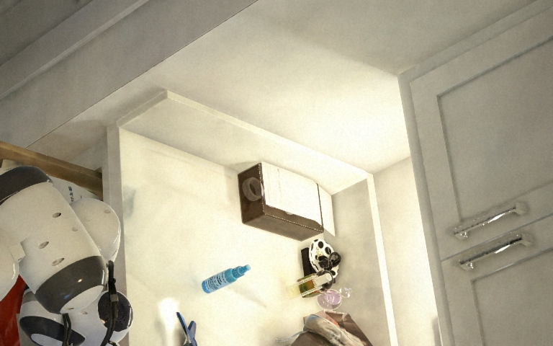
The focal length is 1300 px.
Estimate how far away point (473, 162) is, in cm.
246.5
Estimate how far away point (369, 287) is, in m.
2.960
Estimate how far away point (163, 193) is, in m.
2.745
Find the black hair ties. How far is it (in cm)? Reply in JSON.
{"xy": [327, 264], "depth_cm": 298.5}
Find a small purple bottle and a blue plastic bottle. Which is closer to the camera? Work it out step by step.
Small purple bottle: at (333, 296), depth ≈ 297.5 cm
Blue plastic bottle: at (214, 285), depth ≈ 269.9 cm
Comparison: 269.9 < 297.5
Answer: blue plastic bottle
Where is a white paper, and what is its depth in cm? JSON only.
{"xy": [281, 187], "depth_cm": 293.1}
